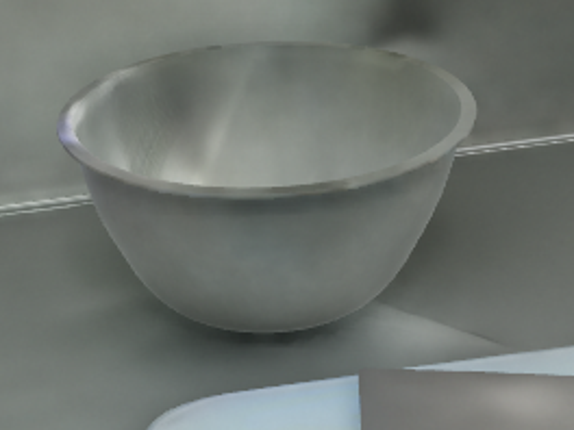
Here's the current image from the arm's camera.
So how far away from us is point [359, 122] in this picture? Answer: about 62.3 cm
So how far away from us is point [214, 38] in this picture? Answer: about 66.3 cm
So how far away from us is the steel bowl @ [275, 190] in this picture? Answer: about 48.4 cm
So how far away from us is point [16, 248] in this picture? Answer: about 62.9 cm
So how far away from us is point [394, 183] in this picture? Answer: about 50.3 cm
So how far away from us is point [390, 124] in this picture? Answer: about 61.3 cm
From this vantage point, how far off is point [42, 359]? Answer: about 53.6 cm
